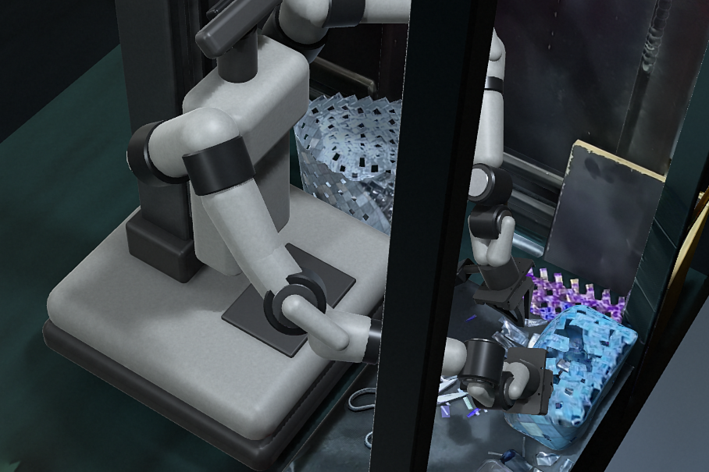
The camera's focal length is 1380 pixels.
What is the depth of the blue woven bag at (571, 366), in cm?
233.2
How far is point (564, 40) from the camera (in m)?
2.459
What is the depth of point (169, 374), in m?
2.307
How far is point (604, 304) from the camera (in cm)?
273.4
